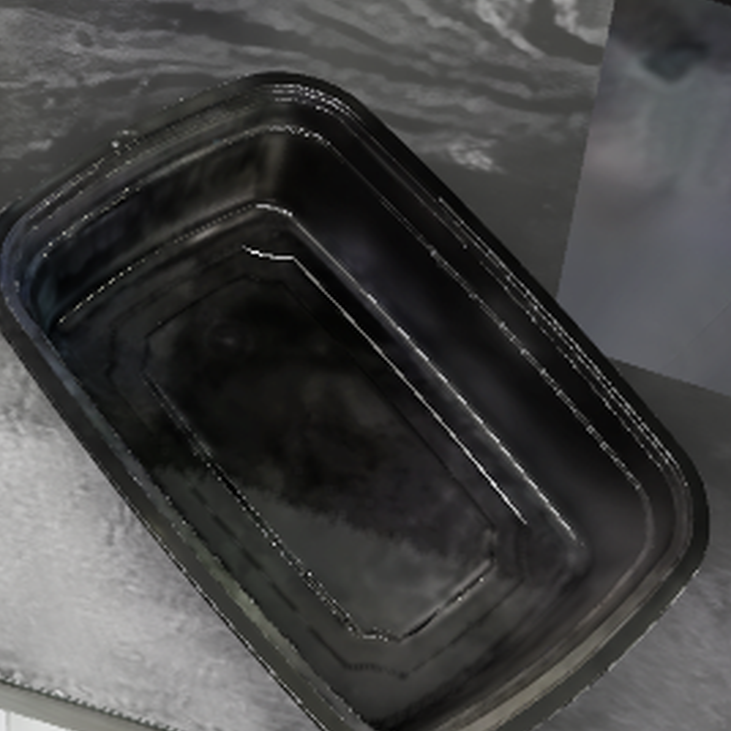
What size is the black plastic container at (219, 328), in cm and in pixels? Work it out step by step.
Actual span ≈ 22.8 cm
Edge pixels: (112, 136), (586, 689)
Apparent span = √((586 − 112)² + (689 − 136)²) = 728 px
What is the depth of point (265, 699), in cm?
42.2
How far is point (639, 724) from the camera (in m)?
0.440
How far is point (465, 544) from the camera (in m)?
0.453
